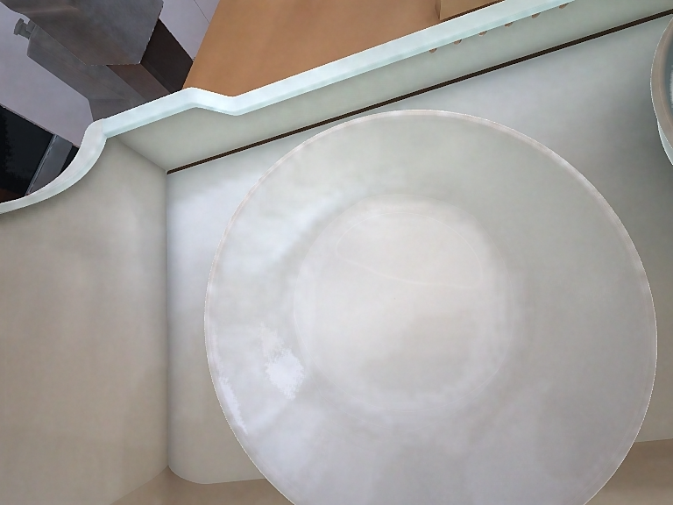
Input: Please give distance of the point at (x=442, y=346) from the deep dish at (x=420, y=257).
Output: 3.8 cm
Input: Identify whichever of the deep dish at (x=420, y=257) and the point at (x=160, y=374) lies farther from the camera.
Output: the point at (x=160, y=374)
Input: What depth would a depth sensor at the camera report for the point at (x=414, y=329)?
Output: 12.1 cm
Input: checking depth order, the point at (x=442, y=346) or the point at (x=440, y=99) nearer the camera?
Output: the point at (x=442, y=346)
Input: Depth-wise, the point at (x=431, y=380) or the point at (x=604, y=81): which comes first?
Output: the point at (x=431, y=380)
